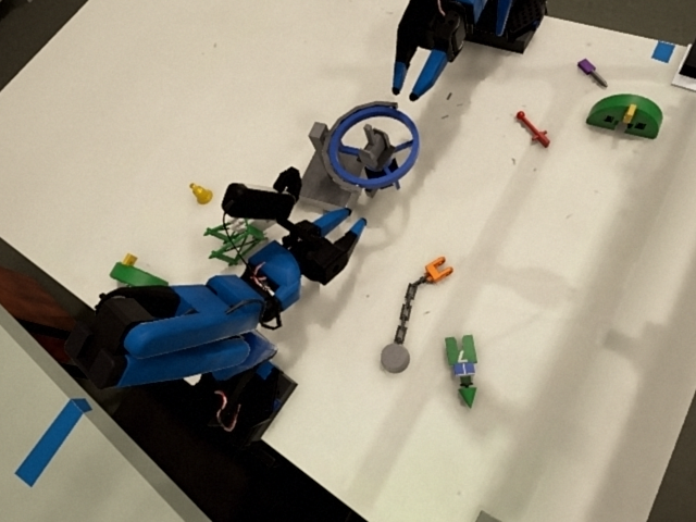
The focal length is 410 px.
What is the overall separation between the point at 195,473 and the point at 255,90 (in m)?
0.825

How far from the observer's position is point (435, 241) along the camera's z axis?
54.0cm

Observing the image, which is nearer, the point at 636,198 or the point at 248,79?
the point at 636,198

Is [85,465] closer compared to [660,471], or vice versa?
[660,471]

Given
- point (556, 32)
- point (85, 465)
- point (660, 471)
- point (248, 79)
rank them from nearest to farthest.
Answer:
1. point (660, 471)
2. point (85, 465)
3. point (556, 32)
4. point (248, 79)

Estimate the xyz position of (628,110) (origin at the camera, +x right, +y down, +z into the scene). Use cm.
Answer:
(34.7, -18.6, 49.1)

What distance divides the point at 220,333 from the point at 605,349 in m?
0.406

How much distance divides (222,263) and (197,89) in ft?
1.183

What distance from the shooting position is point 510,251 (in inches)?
20.07

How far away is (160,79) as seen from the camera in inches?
31.31

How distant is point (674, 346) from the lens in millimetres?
427

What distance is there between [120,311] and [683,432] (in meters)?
1.268

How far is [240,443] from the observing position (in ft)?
1.562

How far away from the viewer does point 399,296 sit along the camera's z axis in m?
0.524

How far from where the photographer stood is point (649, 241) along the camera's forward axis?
0.472m

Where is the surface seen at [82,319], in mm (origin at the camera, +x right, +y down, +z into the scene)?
(-967, 212, 1556)

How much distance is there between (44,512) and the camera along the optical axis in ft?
1.758
